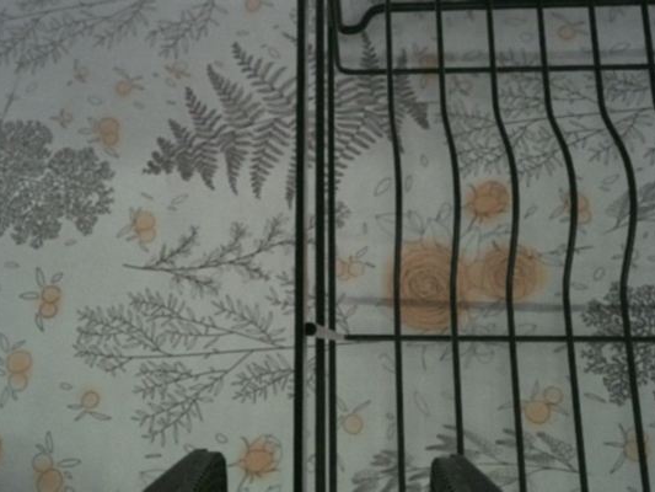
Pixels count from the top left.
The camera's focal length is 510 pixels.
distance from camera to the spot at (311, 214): 26.8cm
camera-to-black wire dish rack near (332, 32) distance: 22.0cm
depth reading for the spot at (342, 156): 27.4cm
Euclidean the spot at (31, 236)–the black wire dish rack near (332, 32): 19.0cm
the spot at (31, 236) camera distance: 26.7cm
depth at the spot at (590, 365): 25.2cm
